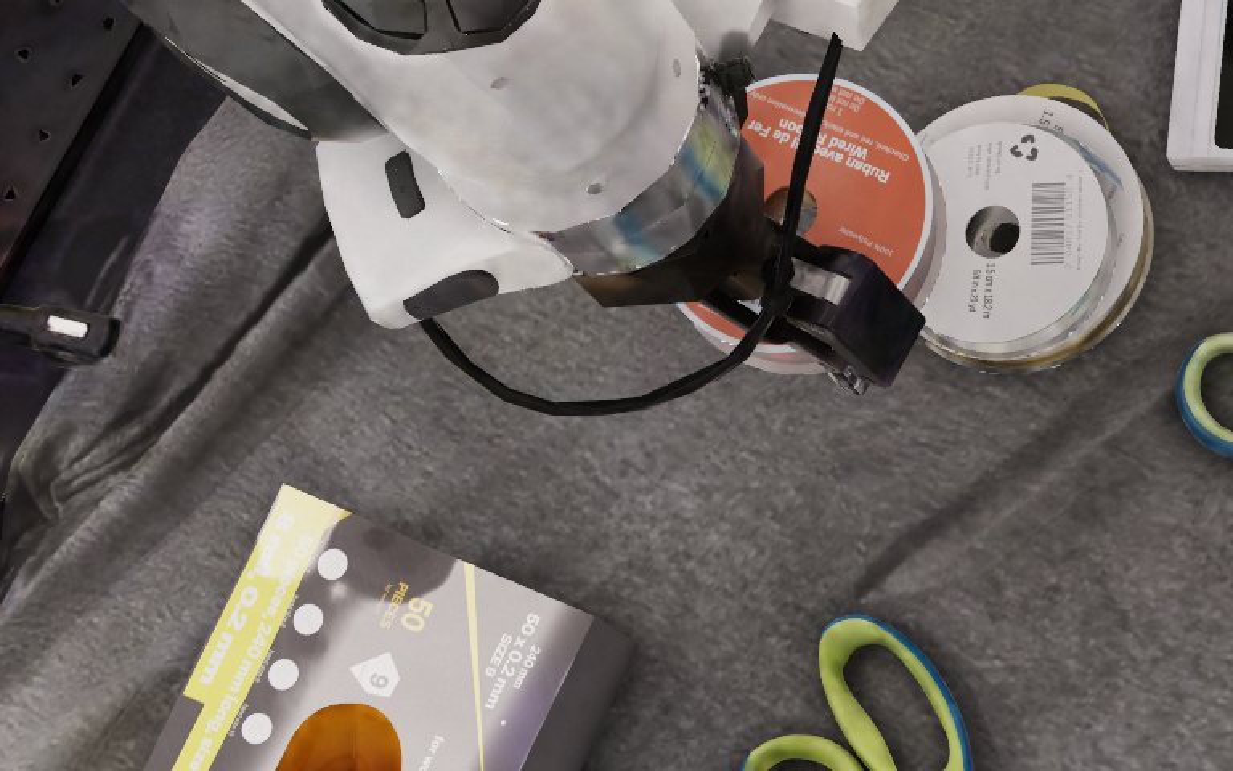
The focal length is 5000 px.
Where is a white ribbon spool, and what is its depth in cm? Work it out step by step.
Position in the image: (1073, 248)
Edges: (1019, 356), (1026, 123)
Apparent size = sqrt((1026 - 1019)^2 + (356 - 123)^2) = 233 px
Real size: about 8.3 cm
Distance from the camera = focal length * real size / apparent size = 5000 * 8.3 / 233 = 178.1 cm
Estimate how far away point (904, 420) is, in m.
1.809
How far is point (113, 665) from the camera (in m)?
1.865
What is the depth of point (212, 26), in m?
1.466
